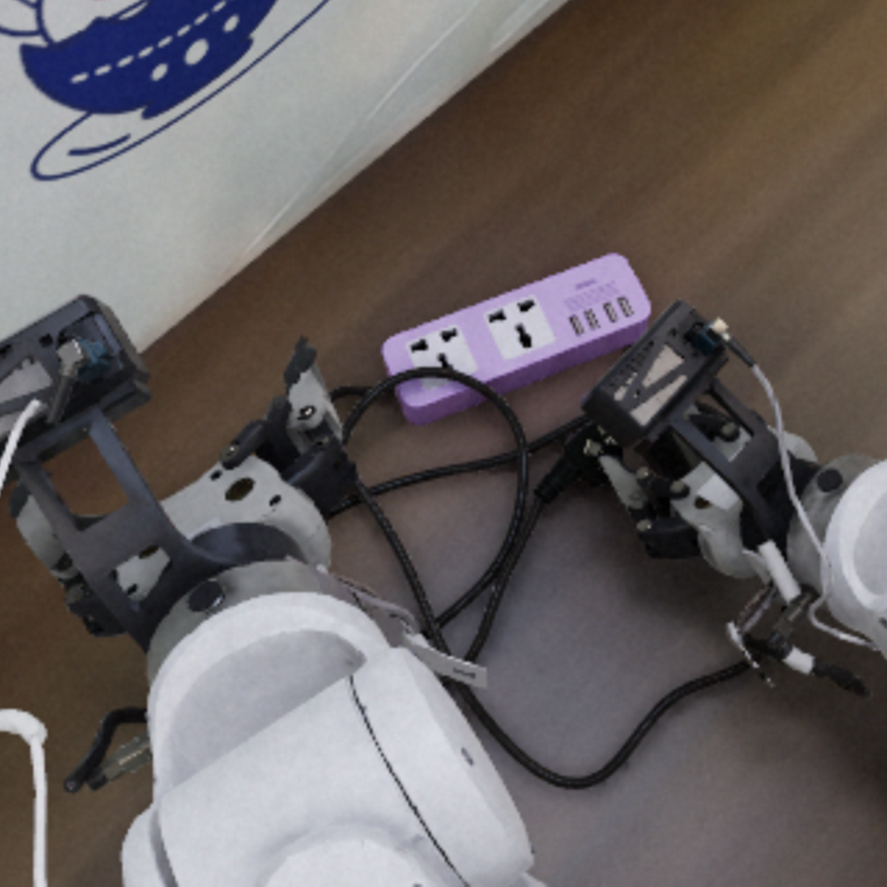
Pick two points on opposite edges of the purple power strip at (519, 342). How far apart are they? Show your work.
Physical size ≈ 5.5 cm
Opposite edges: (501, 295), (534, 380)
Size in the image = sqrt((534 - 501)^2 + (380 - 295)^2) = 91 px
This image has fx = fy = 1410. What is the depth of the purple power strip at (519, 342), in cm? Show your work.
Depth = focal length * physical size / size in the image = 1410 * 5.5 / 91 = 85.2 cm
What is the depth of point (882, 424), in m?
0.853
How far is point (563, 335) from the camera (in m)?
0.836
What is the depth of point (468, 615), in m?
0.801
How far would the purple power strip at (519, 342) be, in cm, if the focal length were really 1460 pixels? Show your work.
Depth = focal length * physical size / size in the image = 1460 * 5.5 / 91 = 88.2 cm
